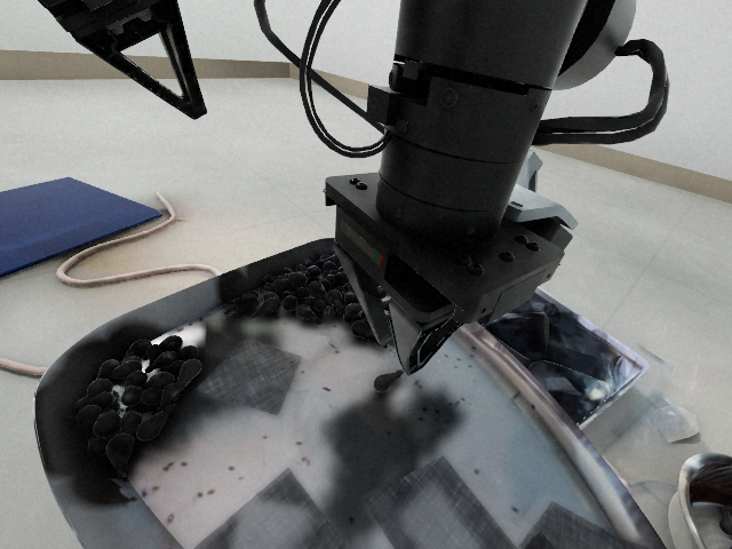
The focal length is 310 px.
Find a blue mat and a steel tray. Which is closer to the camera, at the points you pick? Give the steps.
Blue mat: pixel (40, 228), depth ≈ 51.7 cm
Steel tray: pixel (459, 390), depth ≈ 22.8 cm
Compare the depths: 22.8 < 51.7
Answer: steel tray
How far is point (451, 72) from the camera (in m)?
0.10
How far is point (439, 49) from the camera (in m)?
0.09
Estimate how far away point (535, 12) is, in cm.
8.1
